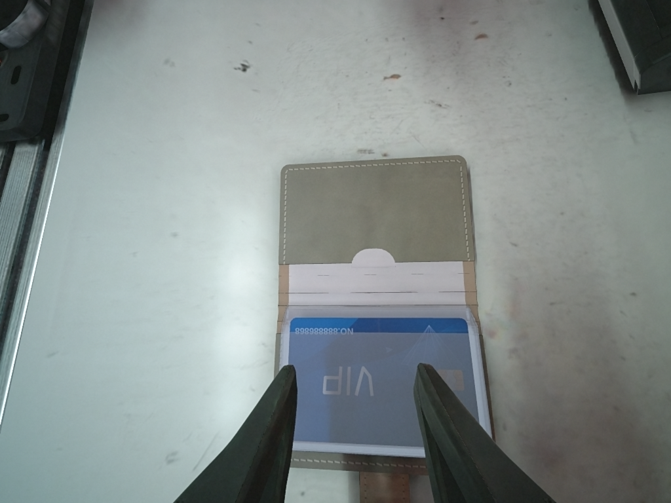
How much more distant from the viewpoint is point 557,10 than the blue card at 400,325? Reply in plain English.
How much farther point 557,10 is than the blue card at 400,325 from the camera: 1.7 inches.
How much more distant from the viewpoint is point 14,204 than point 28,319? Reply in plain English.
The difference in camera distance, point 14,204 minus point 28,319, is 1.0 inches.
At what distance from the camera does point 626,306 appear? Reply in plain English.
Seen from the camera, point 626,306 lies at a depth of 5.0 inches.
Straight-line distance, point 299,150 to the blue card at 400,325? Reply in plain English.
Straight-line distance, point 299,150 to the blue card at 400,325: 4.7 inches.
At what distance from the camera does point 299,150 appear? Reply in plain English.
The camera is separated from point 299,150 by 6.4 inches.
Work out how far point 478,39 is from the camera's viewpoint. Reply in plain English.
The distance between the lens and point 478,39 is 6.6 inches.
